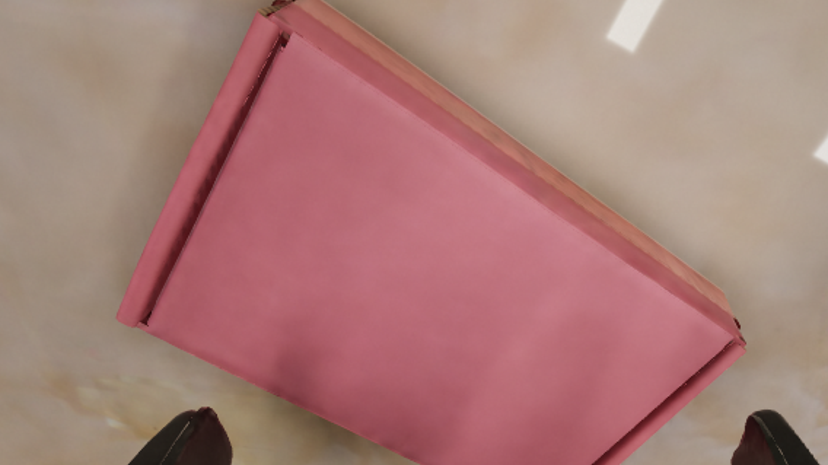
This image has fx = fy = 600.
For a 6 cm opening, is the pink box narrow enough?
no

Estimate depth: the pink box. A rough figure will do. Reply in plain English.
Roughly 14 cm.

